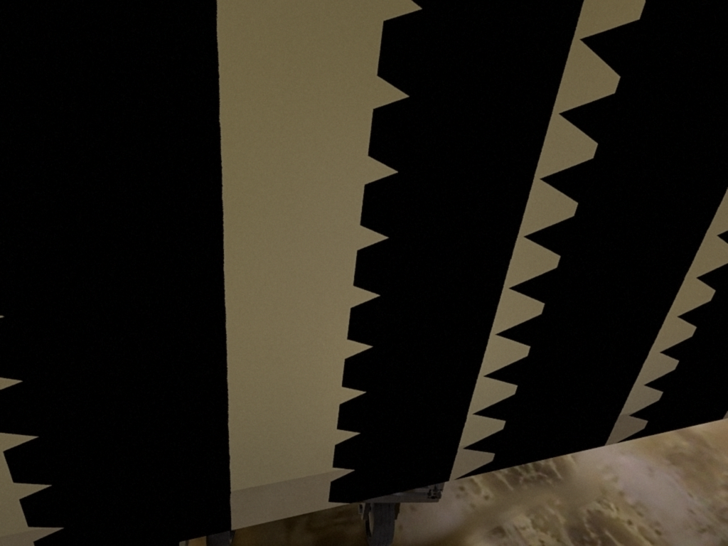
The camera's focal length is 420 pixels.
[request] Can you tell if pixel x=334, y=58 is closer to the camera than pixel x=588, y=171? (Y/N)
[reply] Y
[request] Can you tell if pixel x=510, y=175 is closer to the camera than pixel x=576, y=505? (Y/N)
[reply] Y
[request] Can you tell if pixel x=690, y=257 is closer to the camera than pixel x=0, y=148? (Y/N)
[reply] N
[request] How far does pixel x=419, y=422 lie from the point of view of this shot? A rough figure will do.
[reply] Along the camera's viewing axis, pixel x=419, y=422 is 7 inches out.
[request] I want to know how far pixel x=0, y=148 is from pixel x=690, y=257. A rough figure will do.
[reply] The distance of pixel x=0, y=148 from pixel x=690, y=257 is about 9 inches.
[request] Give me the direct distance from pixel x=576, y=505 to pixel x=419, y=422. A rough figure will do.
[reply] The distance from pixel x=576, y=505 to pixel x=419, y=422 is 49 inches.
